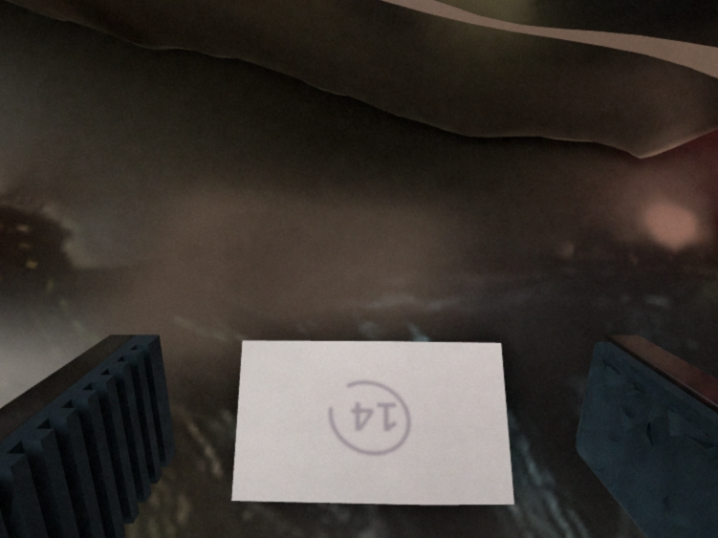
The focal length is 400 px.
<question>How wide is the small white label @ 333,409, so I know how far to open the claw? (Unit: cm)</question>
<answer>3 cm</answer>
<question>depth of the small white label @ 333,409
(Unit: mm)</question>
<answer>89 mm</answer>
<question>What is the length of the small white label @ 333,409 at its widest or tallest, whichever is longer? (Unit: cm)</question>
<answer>6 cm</answer>
